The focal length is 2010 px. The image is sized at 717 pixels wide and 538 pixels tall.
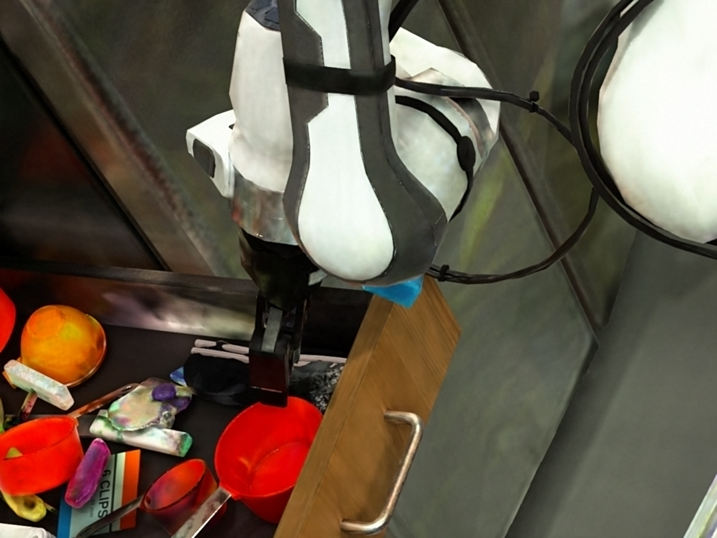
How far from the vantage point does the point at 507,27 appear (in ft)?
6.721

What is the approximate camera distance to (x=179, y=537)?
59.12 inches

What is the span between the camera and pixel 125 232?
168.8 cm

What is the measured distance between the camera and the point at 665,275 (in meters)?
2.464

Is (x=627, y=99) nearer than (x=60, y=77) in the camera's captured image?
Yes

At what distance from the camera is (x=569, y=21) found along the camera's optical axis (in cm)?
219.5

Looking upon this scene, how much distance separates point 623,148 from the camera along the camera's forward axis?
0.959m

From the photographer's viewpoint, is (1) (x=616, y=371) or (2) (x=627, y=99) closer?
(2) (x=627, y=99)

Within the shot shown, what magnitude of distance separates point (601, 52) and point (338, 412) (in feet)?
1.813

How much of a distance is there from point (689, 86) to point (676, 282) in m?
1.537

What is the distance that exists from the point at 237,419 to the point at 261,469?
4.9cm

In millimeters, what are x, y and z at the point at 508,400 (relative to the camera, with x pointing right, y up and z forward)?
(162, -142, 2170)

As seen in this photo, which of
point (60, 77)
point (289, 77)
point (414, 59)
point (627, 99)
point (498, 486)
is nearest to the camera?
point (627, 99)

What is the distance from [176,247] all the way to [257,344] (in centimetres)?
29.6

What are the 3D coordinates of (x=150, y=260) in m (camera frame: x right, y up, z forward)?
(-0.178, 0.007, 1.714)

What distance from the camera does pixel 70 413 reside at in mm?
1638

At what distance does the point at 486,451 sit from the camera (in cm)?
214.9
